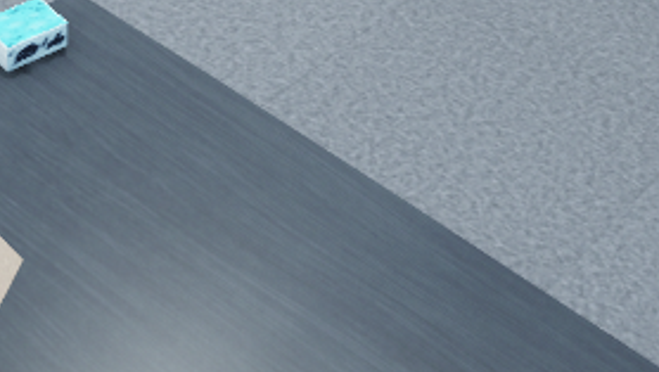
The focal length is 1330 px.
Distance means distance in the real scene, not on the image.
distance from point x=503, y=311 to point x=261, y=261 is roughly 0.21 metres
distance from the cyan block near x=29, y=20 to point x=631, y=138 is roughly 1.06 metres
distance from point x=413, y=152 to point x=608, y=221 is roughly 0.29 metres
distance from point x=368, y=280 to point x=316, y=240 is roughly 0.06 metres
Between point x=608, y=221 and point x=316, y=240, the lens is nearest to point x=316, y=240.
Of the two, point x=503, y=311 and point x=413, y=152, the one nearest the camera is point x=503, y=311.
From the lens, the cyan block near x=29, y=20 is about 1.30 metres away.
The range from the camera to point x=631, y=138 is 2.05 metres.
